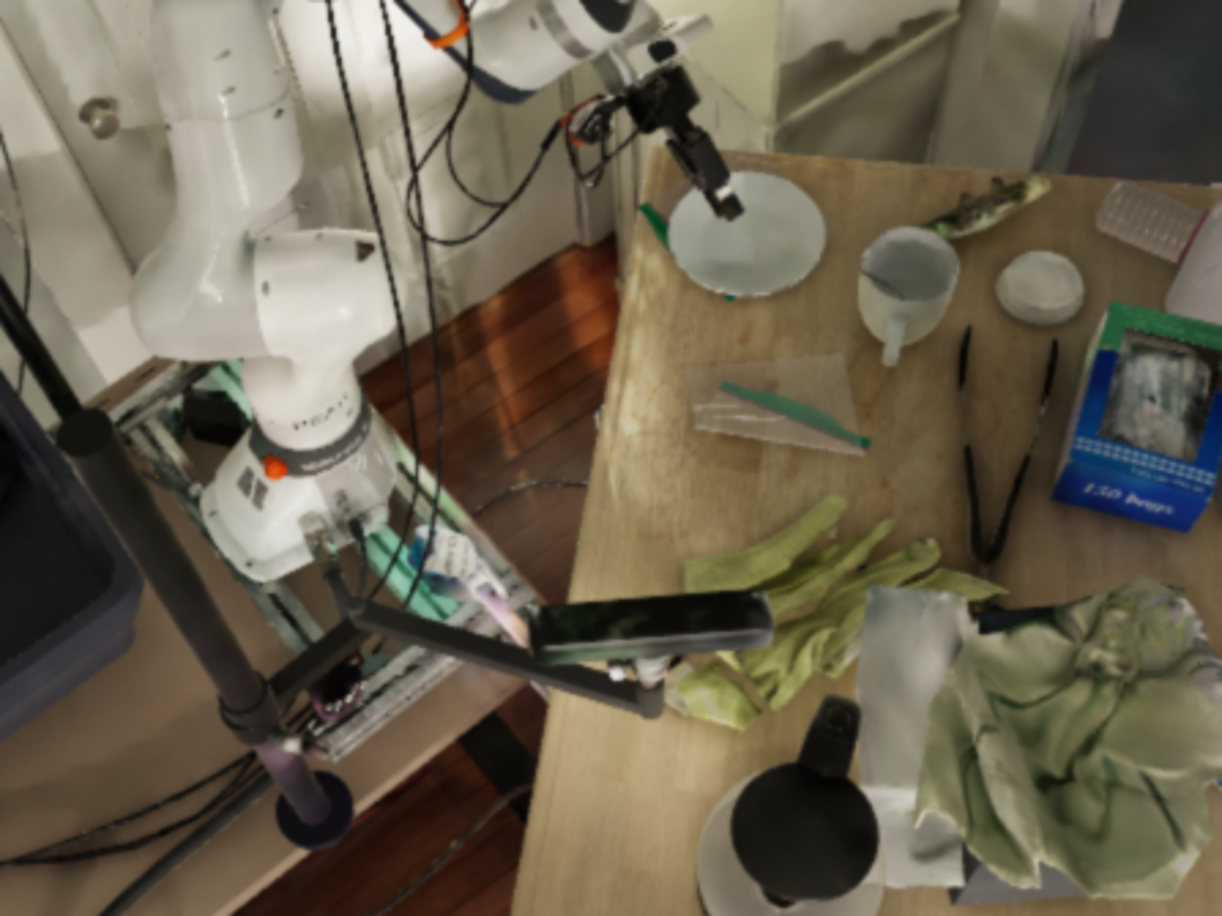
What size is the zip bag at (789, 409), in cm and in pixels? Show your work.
True size ≈ 16.5 cm
Edge pixels: (694, 418), (852, 404)
Size in pixels = √((852 − 694)² + (418 − 404)²) = 159 px
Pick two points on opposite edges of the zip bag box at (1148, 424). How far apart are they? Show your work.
True size ≈ 21.1 cm
Edge pixels: (1125, 518), (1176, 314)
Size in pixels = √((1176 − 1125)² + (518 − 314)²) = 210 px
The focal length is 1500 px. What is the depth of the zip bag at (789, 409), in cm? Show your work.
Distance from the camera = focal length × true size ÷ size in pixels = 1500 × 16.5 ÷ 159 = 155.7 cm
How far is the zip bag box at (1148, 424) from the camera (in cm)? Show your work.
Distance from the camera = focal length × true size ÷ size in pixels = 1500 × 21.1 ÷ 210 = 150.7 cm
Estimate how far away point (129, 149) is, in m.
2.062
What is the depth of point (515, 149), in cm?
254.3
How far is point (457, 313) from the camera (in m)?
2.802
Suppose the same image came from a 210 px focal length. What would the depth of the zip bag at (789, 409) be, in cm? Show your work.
Distance from the camera = focal length × true size ÷ size in pixels = 210 × 16.5 ÷ 159 = 21.8 cm
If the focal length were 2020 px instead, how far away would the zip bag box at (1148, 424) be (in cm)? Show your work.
Distance from the camera = focal length × true size ÷ size in pixels = 2020 × 21.1 ÷ 210 = 203.0 cm
